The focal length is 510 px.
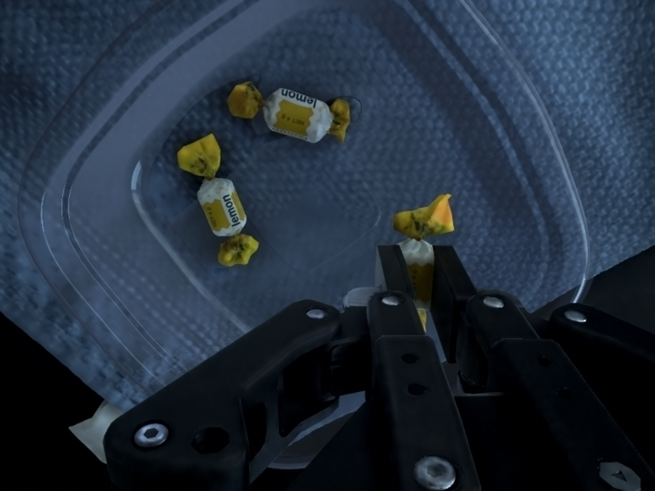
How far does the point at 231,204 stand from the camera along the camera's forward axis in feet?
0.69

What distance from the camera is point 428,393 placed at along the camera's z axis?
3.39 inches

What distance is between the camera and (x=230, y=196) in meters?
0.21

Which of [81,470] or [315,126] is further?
[81,470]

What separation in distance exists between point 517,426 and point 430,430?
0.068 ft

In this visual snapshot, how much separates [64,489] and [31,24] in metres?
0.27

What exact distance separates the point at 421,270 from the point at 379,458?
0.287 feet

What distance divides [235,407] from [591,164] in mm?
192

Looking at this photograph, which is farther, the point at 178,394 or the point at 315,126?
the point at 315,126

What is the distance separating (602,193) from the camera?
0.22m

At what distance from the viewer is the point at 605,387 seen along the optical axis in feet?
0.40

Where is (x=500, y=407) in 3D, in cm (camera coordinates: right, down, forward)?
(3.2, 3.0, 9.4)

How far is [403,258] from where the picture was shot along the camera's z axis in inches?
6.13

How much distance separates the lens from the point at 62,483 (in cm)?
31.0

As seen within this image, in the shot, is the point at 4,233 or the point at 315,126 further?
the point at 4,233

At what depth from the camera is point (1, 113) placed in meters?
0.21

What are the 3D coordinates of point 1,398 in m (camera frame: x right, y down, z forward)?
(-0.181, 0.085, 0.284)
